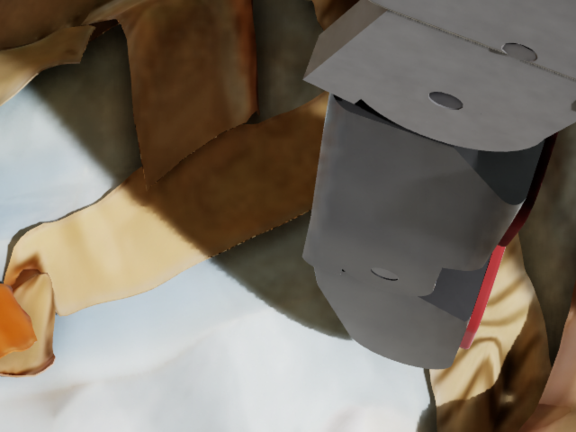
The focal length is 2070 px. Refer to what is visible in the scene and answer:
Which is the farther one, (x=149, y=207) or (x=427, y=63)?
(x=149, y=207)

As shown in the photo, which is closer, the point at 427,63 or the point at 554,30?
the point at 554,30

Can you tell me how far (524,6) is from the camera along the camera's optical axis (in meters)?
0.291

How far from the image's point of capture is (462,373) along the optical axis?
1.678 ft

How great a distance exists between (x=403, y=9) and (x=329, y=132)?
65mm

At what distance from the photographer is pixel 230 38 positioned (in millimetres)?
528

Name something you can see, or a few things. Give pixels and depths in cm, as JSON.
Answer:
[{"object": "tan card scrap", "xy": [194, 64], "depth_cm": 52.6}]

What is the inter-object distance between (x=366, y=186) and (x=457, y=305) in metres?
0.067

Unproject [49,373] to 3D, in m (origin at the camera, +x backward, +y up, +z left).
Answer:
(-0.519, -0.040, 0.060)

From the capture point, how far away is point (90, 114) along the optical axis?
538 mm

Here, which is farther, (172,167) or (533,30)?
(172,167)

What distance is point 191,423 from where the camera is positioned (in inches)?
20.21

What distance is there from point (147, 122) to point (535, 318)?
11.0 cm

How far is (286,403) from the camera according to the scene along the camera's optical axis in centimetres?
51.4

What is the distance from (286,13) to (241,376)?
99mm

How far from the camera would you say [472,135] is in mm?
344

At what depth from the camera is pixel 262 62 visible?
1.783 ft

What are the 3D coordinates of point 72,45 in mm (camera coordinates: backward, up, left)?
(-526, 43, 55)
